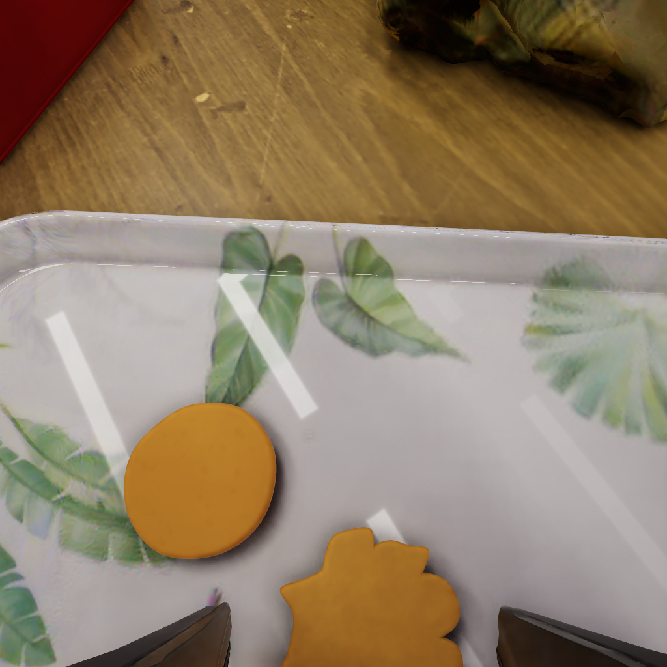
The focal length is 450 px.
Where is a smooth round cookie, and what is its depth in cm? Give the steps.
Location: (195, 476)
Edge pixels: (199, 403), (199, 558)
Apparent span = 558 - 403 = 155 px
Physical span ≈ 4.2 cm
Distance from the camera = focal length · physical span / apparent span = 450 · 4.2 / 155 = 12.2 cm
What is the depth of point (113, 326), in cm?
15.5
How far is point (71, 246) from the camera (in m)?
0.162
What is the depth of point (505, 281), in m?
0.158
